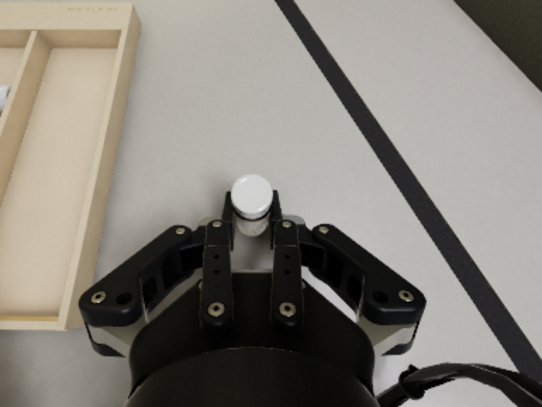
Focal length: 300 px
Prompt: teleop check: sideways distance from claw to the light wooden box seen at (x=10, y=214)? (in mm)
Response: 190 millimeters left, more or less.

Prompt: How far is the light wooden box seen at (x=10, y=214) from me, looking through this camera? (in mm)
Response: The camera is 234 millimeters from the light wooden box seen at (x=10, y=214).

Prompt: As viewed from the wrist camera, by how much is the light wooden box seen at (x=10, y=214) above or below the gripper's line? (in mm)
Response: Roughly 24 millimeters down.

